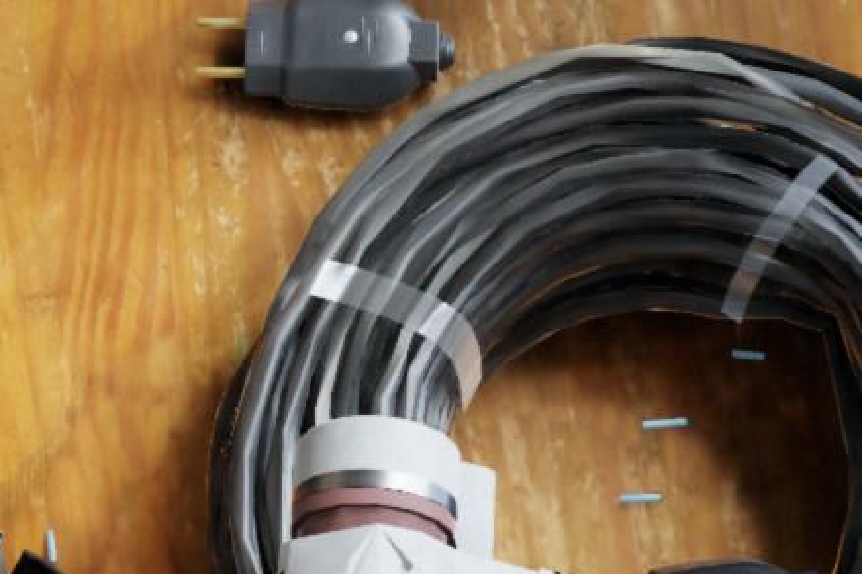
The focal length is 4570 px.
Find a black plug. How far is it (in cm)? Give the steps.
Pixel: (381, 71)
Edge pixels: (245, 54), (454, 54)
Span in the image = 454 - 245 = 209 px
True span ~ 7.4 cm
Distance = focal length * true span / span in the image = 4570 * 7.4 / 209 = 161.8 cm
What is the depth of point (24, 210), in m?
1.622
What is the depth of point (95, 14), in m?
1.644
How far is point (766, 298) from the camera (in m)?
1.542
